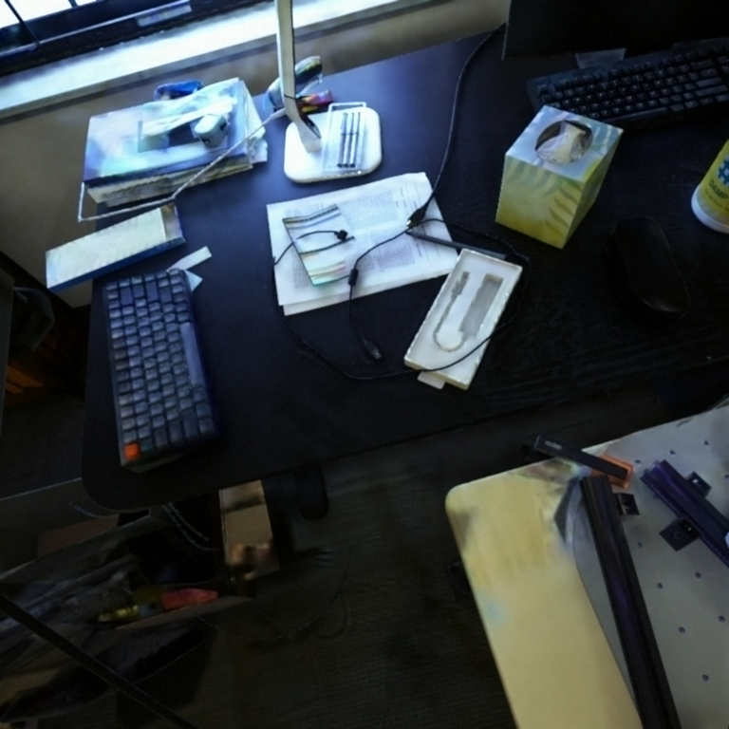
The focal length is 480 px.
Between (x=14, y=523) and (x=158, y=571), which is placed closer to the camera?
(x=158, y=571)

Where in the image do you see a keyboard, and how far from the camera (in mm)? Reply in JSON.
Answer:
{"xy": [160, 354], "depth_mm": 690}

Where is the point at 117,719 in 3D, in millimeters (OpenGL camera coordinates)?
(-603, -864, -1166)

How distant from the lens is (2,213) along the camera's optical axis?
4.149 feet

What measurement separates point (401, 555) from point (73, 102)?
1.316 m

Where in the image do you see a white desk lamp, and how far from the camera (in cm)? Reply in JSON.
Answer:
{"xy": [302, 168], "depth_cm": 86.5}

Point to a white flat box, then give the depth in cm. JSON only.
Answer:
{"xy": [126, 251], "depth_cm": 82.5}

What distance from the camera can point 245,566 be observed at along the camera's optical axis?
1.104 m

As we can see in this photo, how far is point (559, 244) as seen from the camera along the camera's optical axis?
71.7cm

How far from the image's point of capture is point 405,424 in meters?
0.634

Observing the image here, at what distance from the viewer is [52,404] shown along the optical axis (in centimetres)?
159.8

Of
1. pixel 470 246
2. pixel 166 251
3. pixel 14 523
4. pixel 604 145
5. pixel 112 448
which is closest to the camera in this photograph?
pixel 604 145

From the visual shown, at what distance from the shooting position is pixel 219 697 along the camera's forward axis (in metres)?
1.156

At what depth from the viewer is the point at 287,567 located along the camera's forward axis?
1267 mm

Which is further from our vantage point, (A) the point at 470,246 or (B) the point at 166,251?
(B) the point at 166,251

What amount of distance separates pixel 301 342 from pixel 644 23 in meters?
0.716

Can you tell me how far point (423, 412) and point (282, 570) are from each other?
0.843 metres

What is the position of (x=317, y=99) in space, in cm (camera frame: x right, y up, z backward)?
(-9.3, 52.4, -94.5)

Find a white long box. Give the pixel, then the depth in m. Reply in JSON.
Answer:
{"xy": [459, 328], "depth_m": 0.681}

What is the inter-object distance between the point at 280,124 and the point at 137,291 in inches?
17.80

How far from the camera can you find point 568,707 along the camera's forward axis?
0.459 m
